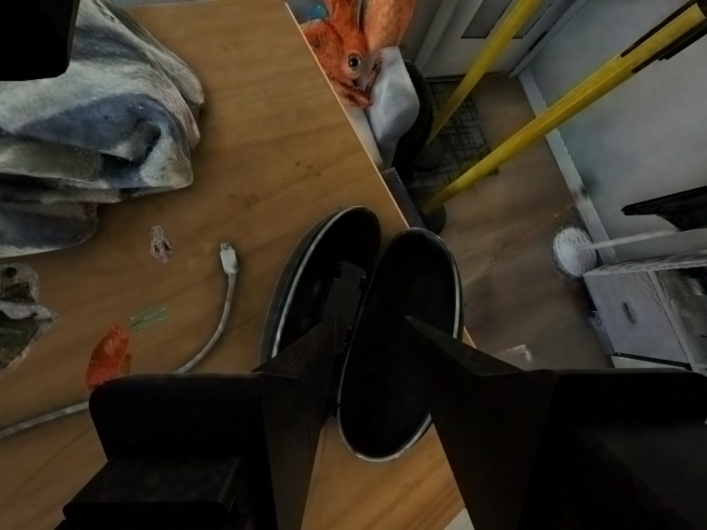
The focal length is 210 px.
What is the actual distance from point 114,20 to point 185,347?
20.2 cm

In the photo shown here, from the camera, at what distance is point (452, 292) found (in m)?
0.156

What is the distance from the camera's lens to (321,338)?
0.260ft

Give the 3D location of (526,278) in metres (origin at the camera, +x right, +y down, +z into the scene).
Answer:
(1.165, 0.090, 1.434)

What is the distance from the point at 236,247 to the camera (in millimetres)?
167

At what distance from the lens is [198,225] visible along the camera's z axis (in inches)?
6.44

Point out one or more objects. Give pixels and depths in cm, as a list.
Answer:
- white cable (230, 255): 15.8 cm

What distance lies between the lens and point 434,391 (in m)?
0.076

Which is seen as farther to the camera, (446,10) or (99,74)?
(446,10)

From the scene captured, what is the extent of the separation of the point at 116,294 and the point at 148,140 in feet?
0.341

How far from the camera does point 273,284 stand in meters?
0.169

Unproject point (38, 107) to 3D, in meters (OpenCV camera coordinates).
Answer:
(-0.151, -0.076, 0.102)

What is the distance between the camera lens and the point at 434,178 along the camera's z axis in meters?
1.386

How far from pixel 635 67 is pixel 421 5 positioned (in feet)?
3.541

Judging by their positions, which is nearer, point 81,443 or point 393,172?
point 81,443

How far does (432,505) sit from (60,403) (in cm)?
26.6

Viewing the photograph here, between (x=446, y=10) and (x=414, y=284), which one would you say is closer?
(x=414, y=284)

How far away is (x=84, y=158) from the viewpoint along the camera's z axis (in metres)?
0.116
